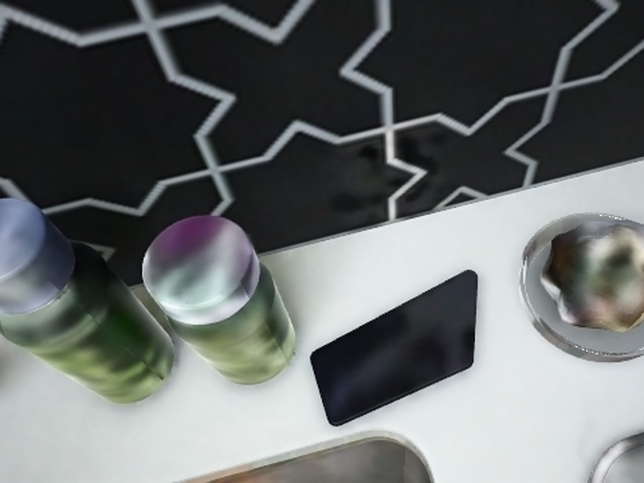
The black slab @ (388, 365) lies at roughly 39.8 cm from the camera.
In this image, the depth of the scourer @ (588, 273) is roughly 36.1 cm.
The camera sees point (167, 39) at a depth of 28.5 cm.
The real-world distance between the green bottle @ (239, 329) and the scourer @ (588, 273) is approximately 21.1 cm.
Seen from the camera, the green bottle @ (239, 329) lies at a depth of 33.6 cm.
Looking through the camera, point (20, 173) is about 33.8 cm away.
Measured from the camera, point (58, 205) is 36.6 cm away.
Point (285, 208) lies at roughly 41.6 cm from the camera.
